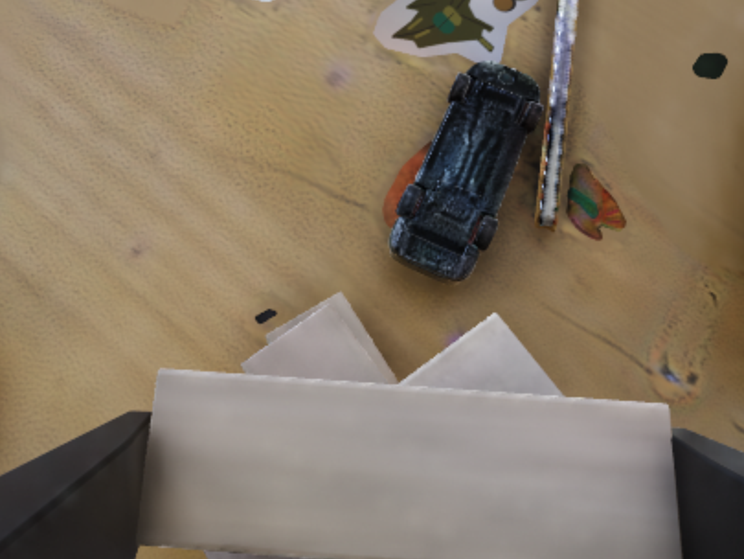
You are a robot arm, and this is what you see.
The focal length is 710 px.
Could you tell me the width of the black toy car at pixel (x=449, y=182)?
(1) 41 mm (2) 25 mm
2
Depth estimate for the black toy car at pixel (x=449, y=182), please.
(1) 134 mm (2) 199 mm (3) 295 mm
2
